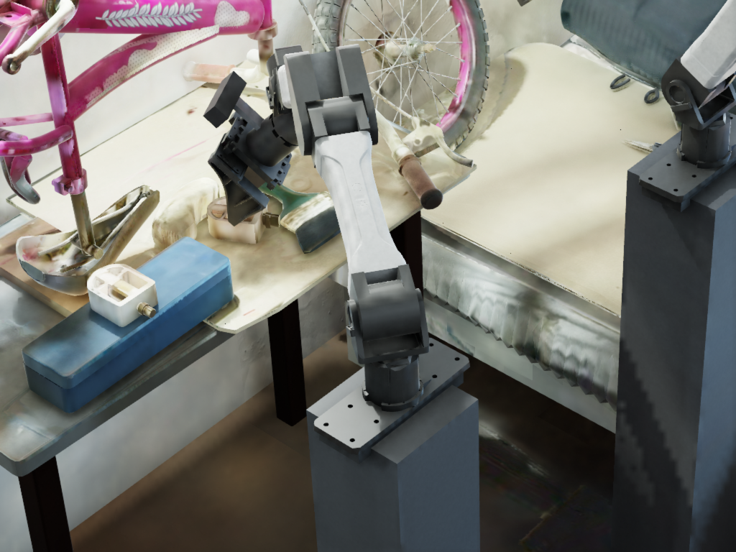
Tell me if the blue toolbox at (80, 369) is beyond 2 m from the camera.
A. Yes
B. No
A. Yes
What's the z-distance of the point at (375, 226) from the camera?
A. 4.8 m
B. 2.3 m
B. 2.3 m
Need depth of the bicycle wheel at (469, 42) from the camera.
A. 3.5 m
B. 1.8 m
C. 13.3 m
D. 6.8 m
A. 3.5 m
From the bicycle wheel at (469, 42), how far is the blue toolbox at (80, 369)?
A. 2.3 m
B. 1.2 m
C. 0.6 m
B. 1.2 m
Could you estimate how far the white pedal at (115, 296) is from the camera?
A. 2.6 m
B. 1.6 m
A. 2.6 m
